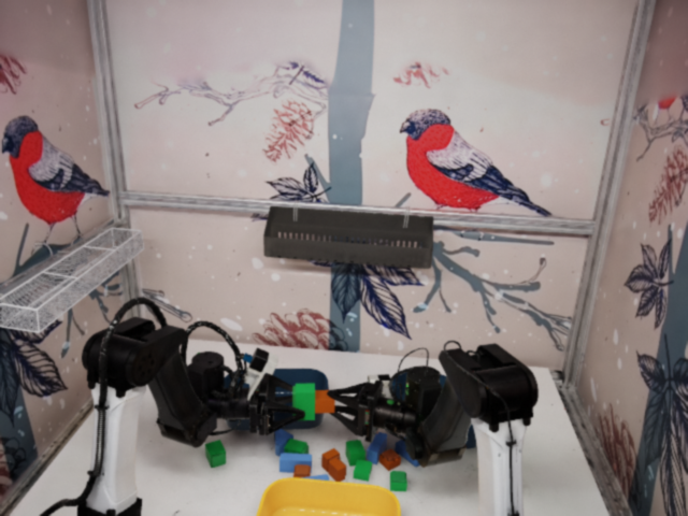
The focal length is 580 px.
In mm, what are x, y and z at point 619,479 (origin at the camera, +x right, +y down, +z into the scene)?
(584, 470, 1225)

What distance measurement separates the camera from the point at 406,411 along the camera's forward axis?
1.065m

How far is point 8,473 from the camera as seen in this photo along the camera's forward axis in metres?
1.151

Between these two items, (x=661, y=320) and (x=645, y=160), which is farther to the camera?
(x=645, y=160)

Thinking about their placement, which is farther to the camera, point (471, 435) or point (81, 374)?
point (81, 374)

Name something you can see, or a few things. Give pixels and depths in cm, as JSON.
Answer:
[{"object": "green toy brick", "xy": [216, 453], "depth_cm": 116.9}, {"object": "blue toy brick", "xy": [286, 466], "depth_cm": 116.3}]

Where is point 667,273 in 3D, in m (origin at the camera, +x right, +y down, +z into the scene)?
(0.574, 0.028, 1.027)

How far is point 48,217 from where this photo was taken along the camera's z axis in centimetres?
123.9

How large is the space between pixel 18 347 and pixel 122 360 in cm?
49.2

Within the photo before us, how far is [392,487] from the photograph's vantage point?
3.704 ft

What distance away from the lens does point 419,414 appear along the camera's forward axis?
102.0cm

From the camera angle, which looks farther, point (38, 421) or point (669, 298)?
point (38, 421)

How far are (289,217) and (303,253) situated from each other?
0.116 metres

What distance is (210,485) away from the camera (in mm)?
1130

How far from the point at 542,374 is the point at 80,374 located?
117.3 cm

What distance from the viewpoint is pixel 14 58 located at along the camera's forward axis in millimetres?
1097

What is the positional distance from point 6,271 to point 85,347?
0.403 meters

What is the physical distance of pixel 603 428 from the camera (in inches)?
52.14
